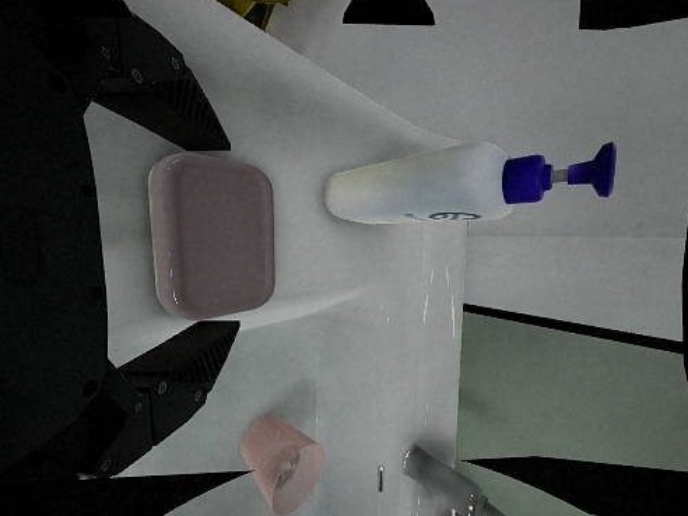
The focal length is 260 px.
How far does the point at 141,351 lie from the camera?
0.227 m

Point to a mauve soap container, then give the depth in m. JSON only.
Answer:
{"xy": [230, 235], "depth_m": 0.171}

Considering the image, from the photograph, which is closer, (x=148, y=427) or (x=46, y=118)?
(x=46, y=118)

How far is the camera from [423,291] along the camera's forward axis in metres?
0.421

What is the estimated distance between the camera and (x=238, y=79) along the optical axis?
19.5 centimetres

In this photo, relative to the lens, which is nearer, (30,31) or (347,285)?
(30,31)

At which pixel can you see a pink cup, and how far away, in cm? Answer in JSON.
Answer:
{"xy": [281, 446], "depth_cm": 32.2}

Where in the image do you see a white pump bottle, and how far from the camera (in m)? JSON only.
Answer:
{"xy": [453, 169], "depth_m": 0.169}

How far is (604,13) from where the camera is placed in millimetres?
15

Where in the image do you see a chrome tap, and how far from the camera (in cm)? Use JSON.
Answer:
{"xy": [453, 492], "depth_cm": 35.4}

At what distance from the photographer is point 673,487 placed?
1.0cm

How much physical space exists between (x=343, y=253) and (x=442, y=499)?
37.9cm

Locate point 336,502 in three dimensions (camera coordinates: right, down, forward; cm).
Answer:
(-0.7, 40.7, 43.8)

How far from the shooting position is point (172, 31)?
0.530 ft

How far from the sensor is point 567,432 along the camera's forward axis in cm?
41.3

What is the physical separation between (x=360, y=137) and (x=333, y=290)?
0.554 feet

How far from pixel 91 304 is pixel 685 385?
1.983 ft

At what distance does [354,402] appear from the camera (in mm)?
409

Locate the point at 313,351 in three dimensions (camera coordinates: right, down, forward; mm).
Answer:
(-43, 155, 438)

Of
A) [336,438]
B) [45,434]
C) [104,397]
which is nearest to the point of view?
[45,434]

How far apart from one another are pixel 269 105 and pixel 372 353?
0.332 metres
